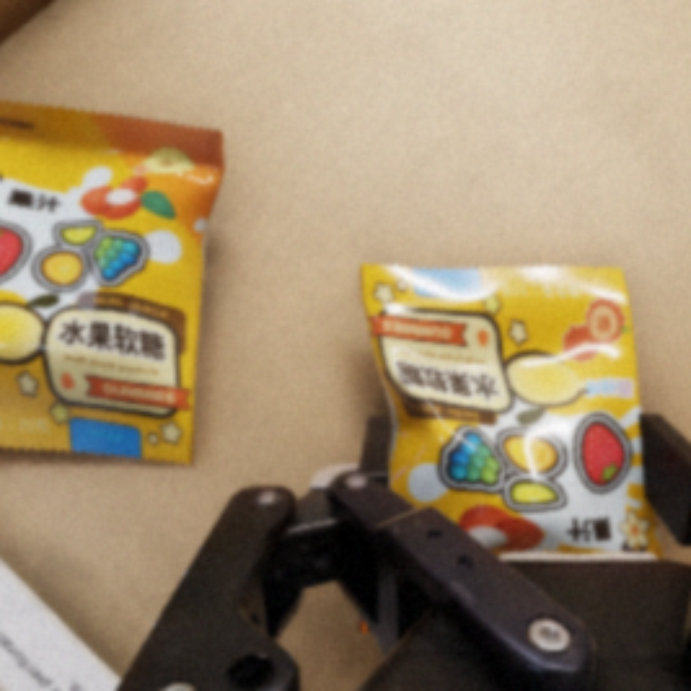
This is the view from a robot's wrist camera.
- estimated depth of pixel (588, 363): 15.4 centimetres
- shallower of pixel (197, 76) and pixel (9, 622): pixel (9, 622)
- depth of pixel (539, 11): 21.3 centimetres
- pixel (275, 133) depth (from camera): 21.0 centimetres
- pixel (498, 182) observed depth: 19.4 centimetres
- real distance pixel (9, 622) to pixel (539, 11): 27.4 centimetres
